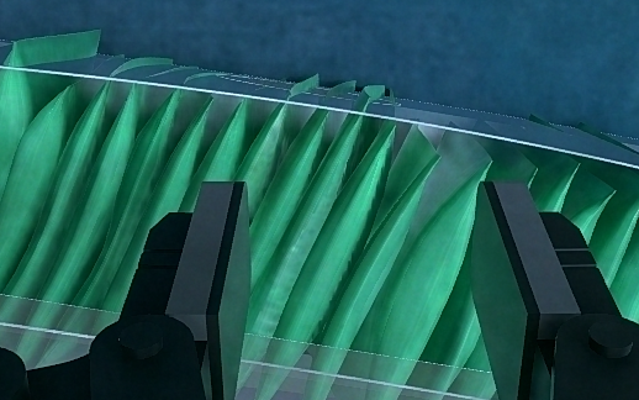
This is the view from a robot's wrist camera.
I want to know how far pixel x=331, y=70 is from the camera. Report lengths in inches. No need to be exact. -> 13
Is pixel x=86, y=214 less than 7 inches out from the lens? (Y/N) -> N
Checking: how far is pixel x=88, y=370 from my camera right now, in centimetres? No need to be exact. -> 11
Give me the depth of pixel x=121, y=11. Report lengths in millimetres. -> 317
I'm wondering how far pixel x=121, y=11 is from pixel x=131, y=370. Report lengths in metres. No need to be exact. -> 0.23
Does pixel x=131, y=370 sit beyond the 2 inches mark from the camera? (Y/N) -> Y
